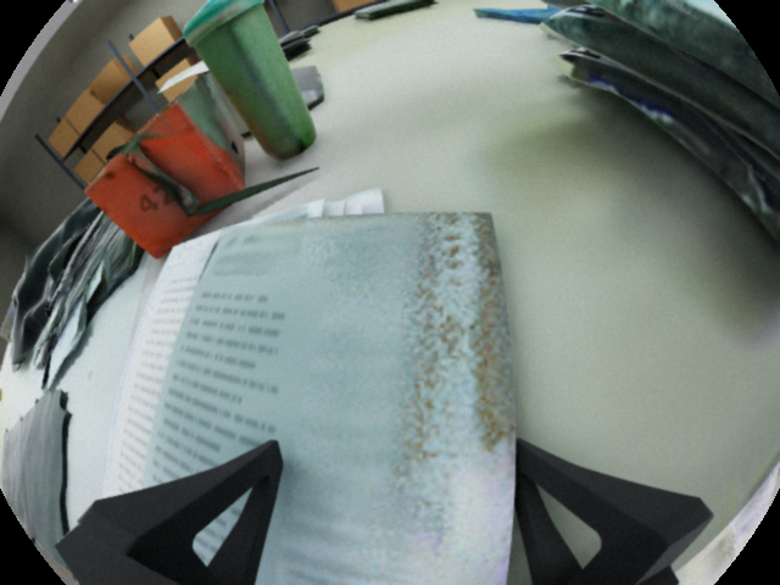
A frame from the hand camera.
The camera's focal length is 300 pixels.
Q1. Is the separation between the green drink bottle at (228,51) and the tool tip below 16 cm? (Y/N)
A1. N

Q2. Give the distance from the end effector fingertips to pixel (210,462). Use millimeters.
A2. Roughly 92 mm.

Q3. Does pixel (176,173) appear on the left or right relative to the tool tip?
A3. Going by the photo, left.

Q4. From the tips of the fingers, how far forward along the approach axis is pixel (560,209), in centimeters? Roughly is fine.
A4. Roughly 8 cm ahead of the tips.

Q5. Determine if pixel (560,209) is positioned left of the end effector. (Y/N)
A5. N

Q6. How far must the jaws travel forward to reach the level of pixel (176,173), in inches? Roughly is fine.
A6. Pixel (176,173): 6 in.

